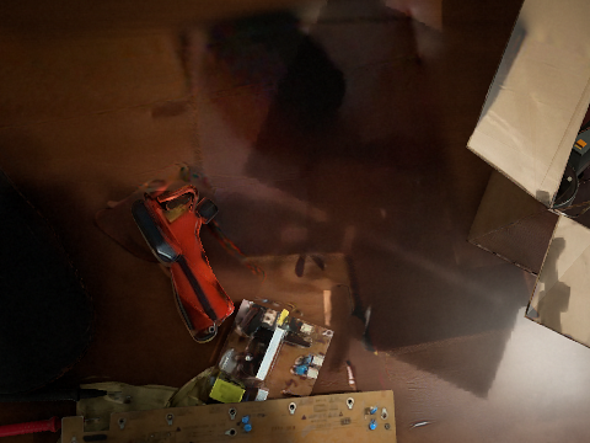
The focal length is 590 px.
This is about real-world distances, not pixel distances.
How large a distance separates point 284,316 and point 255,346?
4.4 cm

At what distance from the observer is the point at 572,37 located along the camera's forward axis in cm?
56.4

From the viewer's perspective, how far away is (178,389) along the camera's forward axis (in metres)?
0.628

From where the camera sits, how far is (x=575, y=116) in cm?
55.4

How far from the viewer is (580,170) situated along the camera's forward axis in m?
0.719

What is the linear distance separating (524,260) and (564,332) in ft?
0.636

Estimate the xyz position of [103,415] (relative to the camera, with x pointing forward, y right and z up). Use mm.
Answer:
(608, -193, -197)

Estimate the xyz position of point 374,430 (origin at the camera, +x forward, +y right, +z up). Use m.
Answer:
(0.621, 0.085, -0.222)

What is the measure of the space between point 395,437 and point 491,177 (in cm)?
34.0

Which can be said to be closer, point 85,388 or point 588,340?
point 588,340

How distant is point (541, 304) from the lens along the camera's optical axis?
514 millimetres

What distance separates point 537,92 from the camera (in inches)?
21.26

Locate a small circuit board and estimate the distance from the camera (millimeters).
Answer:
(295,355), 647 millimeters

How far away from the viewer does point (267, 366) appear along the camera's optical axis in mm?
619

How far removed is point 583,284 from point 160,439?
1.416ft

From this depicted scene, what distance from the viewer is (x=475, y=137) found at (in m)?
0.509

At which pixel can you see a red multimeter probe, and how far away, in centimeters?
(55,426), 59.4 centimeters

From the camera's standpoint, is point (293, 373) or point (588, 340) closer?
point (588, 340)

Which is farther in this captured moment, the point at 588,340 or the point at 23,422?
the point at 23,422
